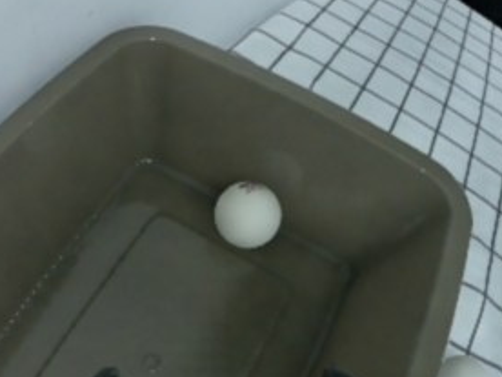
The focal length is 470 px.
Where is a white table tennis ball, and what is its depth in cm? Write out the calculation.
Position in the image: (237, 208)
Opposite edges: (214, 214), (281, 214)
Size in pixels = 281 - 214 = 67 px
Physical size ≈ 3.9 cm
Depth = focal length * physical size / size in pixels = 470 * 3.9 / 67 = 27.4 cm
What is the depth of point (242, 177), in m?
0.294
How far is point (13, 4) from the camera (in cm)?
17.8
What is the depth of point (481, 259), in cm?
32.4
